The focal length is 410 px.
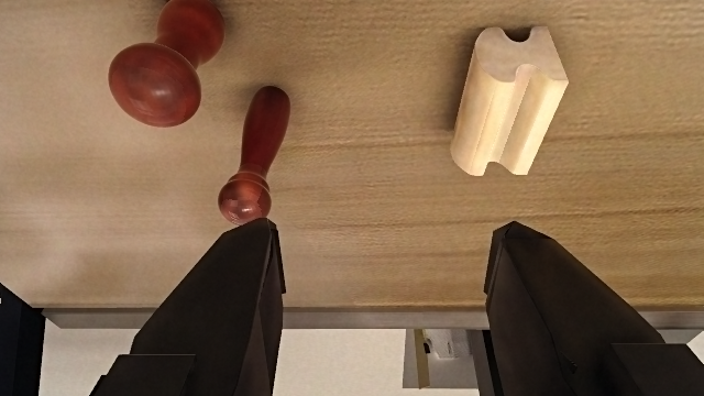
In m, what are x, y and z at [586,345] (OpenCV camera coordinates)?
(0.035, 0.022, 0.061)

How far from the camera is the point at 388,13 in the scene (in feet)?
0.534

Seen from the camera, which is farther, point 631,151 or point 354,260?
point 354,260

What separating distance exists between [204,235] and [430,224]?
14.7cm

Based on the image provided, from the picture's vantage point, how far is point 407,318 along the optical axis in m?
0.349

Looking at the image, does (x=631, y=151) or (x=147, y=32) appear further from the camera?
(x=631, y=151)

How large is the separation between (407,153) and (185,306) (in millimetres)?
164

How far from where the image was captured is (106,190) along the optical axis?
24.2cm

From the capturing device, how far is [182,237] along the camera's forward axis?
0.897ft

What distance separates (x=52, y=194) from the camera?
0.806 ft

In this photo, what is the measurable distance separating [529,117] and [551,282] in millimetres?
104

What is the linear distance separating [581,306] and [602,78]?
0.497 ft

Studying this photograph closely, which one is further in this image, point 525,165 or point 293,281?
point 293,281

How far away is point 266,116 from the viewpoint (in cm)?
17.1

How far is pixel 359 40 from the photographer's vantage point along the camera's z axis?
17.1cm

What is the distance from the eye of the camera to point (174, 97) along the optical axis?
0.420 feet

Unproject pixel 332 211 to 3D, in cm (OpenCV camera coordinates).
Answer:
(-1.2, 0.8, 25.1)
